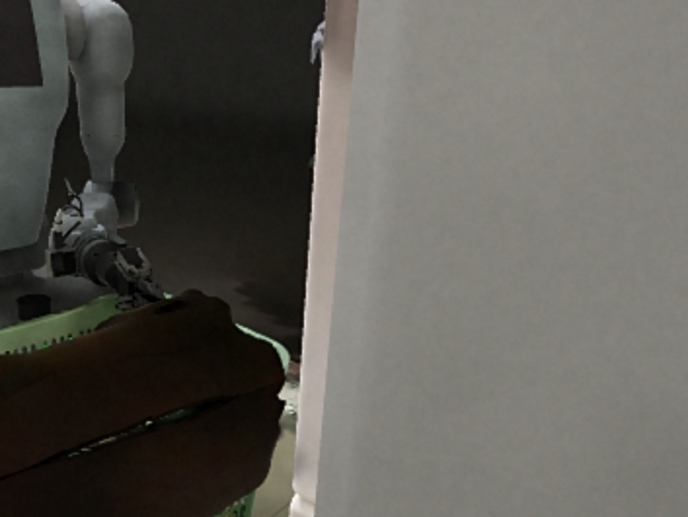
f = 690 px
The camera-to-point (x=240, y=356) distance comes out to eighty-six centimetres.
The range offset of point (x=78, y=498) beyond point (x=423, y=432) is eleven centimetres.
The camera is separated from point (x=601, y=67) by forty-three centimetres.
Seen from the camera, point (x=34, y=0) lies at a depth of one hundred six centimetres.
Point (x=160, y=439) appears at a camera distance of seventy centimetres.
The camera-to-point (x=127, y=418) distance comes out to sixty-eight centimetres.
